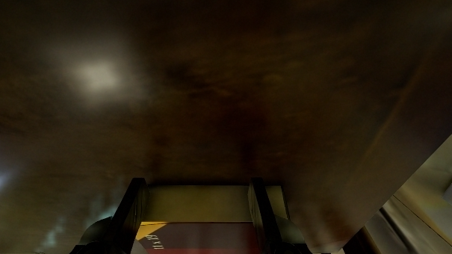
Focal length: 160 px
**What is the projected distance from the fingertips to the surface at (42, 219) along the approach direction? Use a full sentence.**
Along the gripper's pointing direction, the surface at (42, 219) lies ahead of the fingertips by 0.5 centimetres.

**What is the projected distance from the fingertips to the surface at (7, 225) along the approach direction? Use a full sentence.**
Along the gripper's pointing direction, the surface at (7, 225) lies ahead of the fingertips by 0.6 centimetres.

**How much lateral travel brings the tool tip in line with the surface at (7, 225)? Use a full sentence.**
Relative to the jaws, the side-to-side position of the surface at (7, 225) is 21.9 centimetres left.

